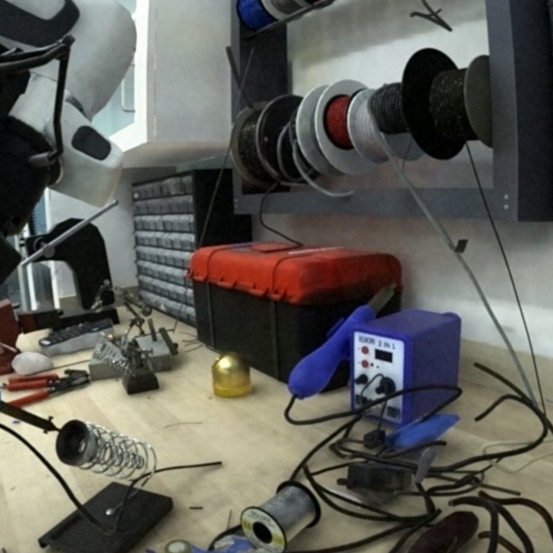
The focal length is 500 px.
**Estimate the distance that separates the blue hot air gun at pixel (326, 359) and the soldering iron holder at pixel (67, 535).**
I get 412 mm.

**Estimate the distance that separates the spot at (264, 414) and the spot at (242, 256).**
I get 325 mm.

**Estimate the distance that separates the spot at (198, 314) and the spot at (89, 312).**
I get 389 mm.

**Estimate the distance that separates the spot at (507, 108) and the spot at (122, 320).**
I get 1168 mm.

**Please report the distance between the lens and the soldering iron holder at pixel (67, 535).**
Roughly 416 mm.

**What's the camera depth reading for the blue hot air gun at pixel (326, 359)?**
Roughly 686 mm from the viewpoint.

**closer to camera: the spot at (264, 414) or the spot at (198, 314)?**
The spot at (264, 414), by the look of it.

